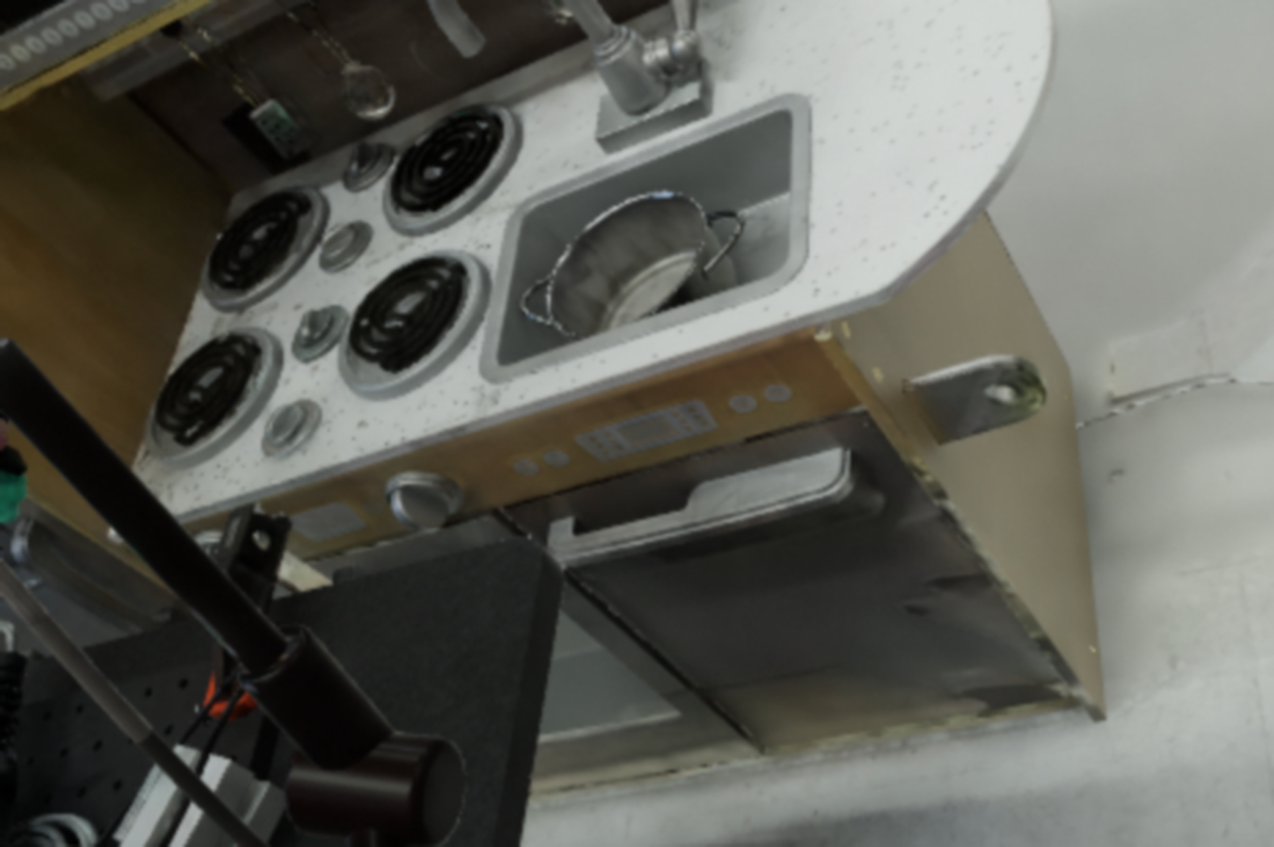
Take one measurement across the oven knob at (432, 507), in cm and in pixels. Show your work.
True span: about 4.7 cm
Opposite edges: (390, 507), (456, 507)
Apparent span = 456 - 390 = 66 px
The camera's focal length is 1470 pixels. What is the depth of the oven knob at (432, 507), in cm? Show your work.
Distance from the camera = focal length * true span / apparent span = 1470 * 4.7 / 66 = 104.7 cm
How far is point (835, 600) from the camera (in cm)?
115.9
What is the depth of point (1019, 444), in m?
1.23
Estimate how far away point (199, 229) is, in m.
1.32
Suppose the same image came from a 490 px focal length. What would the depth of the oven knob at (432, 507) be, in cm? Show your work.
Distance from the camera = focal length * true span / apparent span = 490 * 4.7 / 66 = 34.9 cm
